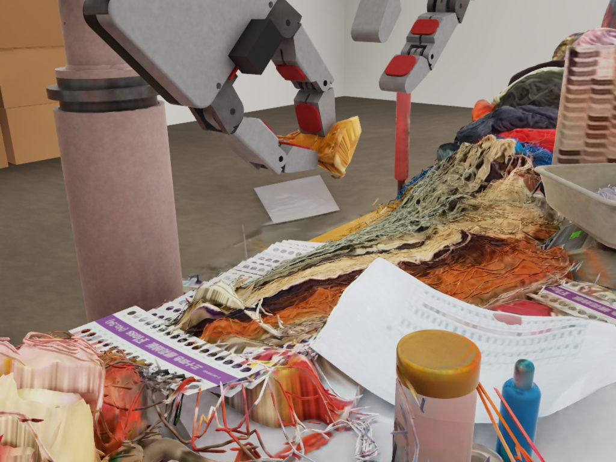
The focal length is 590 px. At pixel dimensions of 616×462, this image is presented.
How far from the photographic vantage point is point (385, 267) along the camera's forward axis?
739 millimetres

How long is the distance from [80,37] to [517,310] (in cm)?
66.3

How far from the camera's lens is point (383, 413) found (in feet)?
1.862

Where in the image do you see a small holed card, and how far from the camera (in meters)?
(575, 295), 0.735 meters

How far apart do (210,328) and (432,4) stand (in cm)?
45.0

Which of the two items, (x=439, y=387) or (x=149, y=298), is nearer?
(x=439, y=387)

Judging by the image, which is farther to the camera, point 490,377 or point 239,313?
point 239,313

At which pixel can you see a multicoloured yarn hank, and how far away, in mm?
(265, 400), 550 mm

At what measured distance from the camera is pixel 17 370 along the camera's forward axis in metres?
0.395

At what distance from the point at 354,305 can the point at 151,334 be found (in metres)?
0.226

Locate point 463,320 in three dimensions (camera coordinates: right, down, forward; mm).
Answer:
(186, 107, 700)

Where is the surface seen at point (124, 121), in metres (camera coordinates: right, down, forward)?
(-0.251, -0.149, 0.801)

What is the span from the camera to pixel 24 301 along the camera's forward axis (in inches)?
84.87

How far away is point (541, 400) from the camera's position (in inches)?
20.27

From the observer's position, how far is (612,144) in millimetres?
1004

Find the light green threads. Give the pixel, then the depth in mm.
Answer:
[446, 203], 1029 mm

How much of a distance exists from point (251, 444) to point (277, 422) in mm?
44

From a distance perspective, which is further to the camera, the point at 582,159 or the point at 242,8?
the point at 582,159

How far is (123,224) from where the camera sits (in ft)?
2.768

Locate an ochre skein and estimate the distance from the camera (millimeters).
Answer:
(329,150), 594 millimeters

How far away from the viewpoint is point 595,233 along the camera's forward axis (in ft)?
2.642
